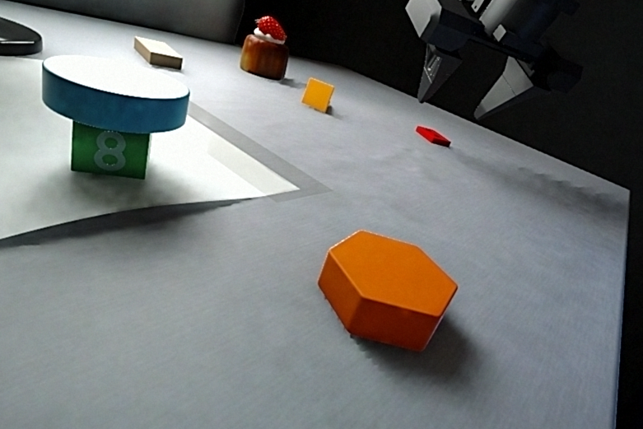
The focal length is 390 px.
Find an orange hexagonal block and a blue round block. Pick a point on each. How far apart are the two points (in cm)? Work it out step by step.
Orange hexagonal block: pixel (392, 288), depth: about 13.2 cm
Blue round block: pixel (97, 97), depth: about 13.9 cm
Gap across the image: about 12.2 cm
Depth gap = 13.9 - 13.2 = 0.7 cm
Distance = sqrt(gap across the image^2 + depth gap^2) = sqrt(12.2^2 + 0.7^2) = 12.2 cm
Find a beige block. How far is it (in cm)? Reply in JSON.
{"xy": [148, 51], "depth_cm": 35.1}
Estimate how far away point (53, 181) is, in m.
0.148
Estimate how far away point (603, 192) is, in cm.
51.1
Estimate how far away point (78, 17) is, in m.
0.435
